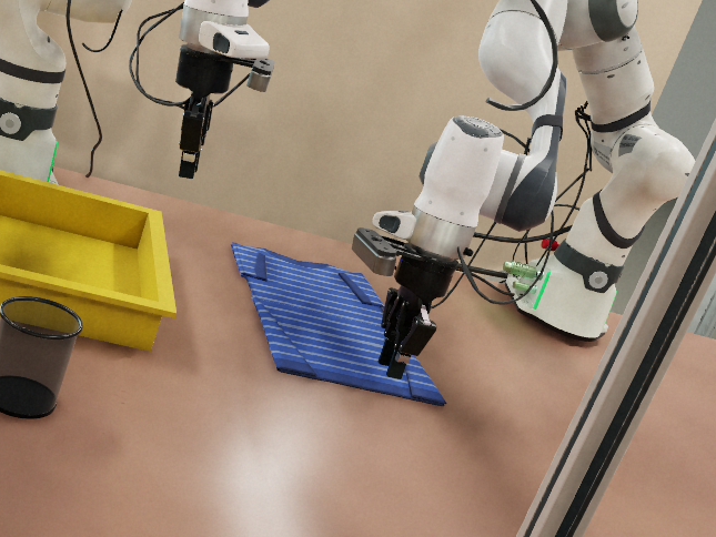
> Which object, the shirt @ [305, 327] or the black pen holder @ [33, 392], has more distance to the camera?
the shirt
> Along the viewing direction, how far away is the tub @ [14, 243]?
~1.52 m
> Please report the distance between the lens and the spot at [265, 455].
~1.23 m
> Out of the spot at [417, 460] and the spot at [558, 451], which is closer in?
the spot at [558, 451]
